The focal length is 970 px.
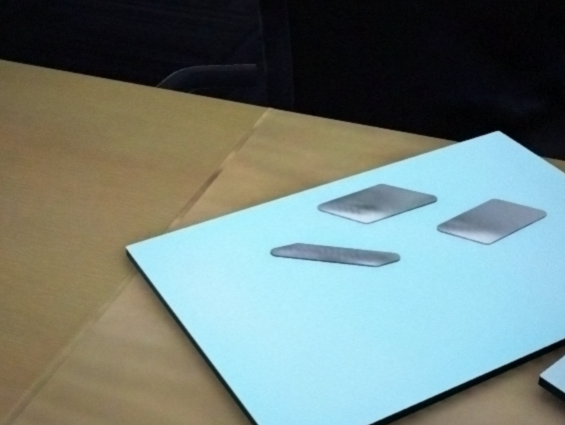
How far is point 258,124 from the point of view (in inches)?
29.66

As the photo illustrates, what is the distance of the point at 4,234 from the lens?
2.074 ft

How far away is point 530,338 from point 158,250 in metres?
0.230

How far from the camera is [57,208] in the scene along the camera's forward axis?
65.7 cm

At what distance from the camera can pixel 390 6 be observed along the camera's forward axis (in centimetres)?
94.0

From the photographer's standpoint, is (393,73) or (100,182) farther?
(393,73)

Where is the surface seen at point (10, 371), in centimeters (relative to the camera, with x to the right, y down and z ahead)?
(-14.7, 8.6, 52.6)

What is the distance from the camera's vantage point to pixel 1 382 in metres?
0.519

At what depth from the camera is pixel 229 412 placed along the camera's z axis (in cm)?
50.0

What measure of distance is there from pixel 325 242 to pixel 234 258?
0.195 feet

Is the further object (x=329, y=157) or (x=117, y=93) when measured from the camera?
(x=117, y=93)

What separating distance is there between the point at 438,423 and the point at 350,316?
0.284ft

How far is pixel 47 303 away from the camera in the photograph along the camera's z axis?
1.881 feet

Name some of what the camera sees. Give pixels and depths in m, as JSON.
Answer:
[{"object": "light blue board", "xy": [478, 269], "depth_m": 0.588}]

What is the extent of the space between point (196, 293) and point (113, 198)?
130 mm

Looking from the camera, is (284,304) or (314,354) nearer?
(314,354)

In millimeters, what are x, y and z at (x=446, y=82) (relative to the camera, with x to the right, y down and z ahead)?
(161, -128, 955)

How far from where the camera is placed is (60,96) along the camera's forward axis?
793 mm
